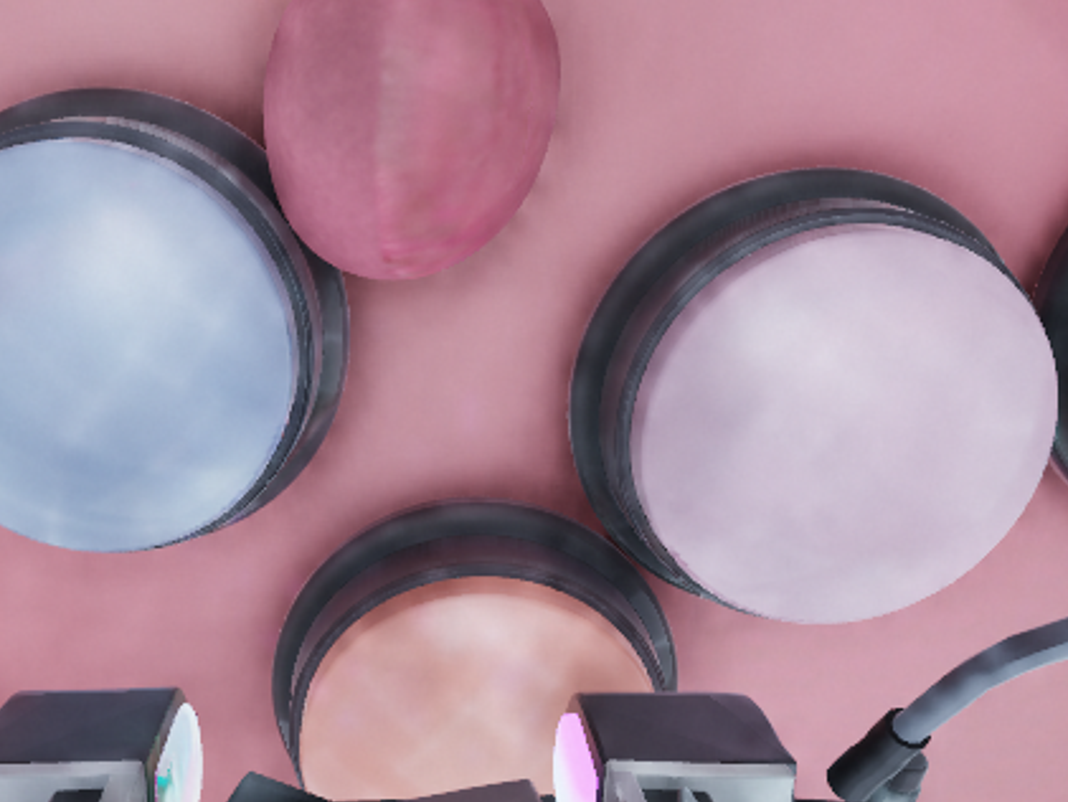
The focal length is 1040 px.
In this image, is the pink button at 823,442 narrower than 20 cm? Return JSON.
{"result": true}
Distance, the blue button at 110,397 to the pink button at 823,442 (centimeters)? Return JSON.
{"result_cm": 11.9}
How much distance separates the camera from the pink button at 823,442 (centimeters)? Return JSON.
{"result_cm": 17.5}
